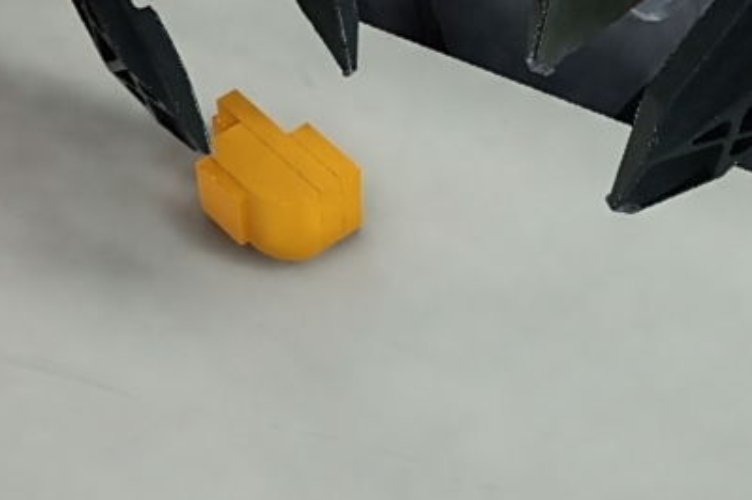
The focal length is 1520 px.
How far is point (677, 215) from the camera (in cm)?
58.7
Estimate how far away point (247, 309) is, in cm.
53.8
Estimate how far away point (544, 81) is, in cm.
77.9
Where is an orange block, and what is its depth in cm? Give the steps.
Position in the image: (282, 192)
Endpoints: (251, 242), (308, 123)
Apparent size = sqrt((308 - 251)^2 + (242 - 123)^2) = 132 px
True size: about 4.8 cm
Depth = focal length * true size / apparent size = 1520 * 4.8 / 132 = 55.3 cm
